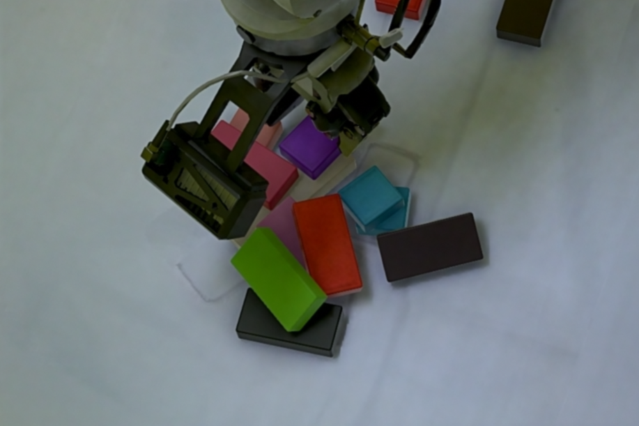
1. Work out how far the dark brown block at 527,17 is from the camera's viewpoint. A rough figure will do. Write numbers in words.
five feet
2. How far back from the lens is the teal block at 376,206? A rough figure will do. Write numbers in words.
five feet
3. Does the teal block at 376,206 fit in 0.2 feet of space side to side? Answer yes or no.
yes
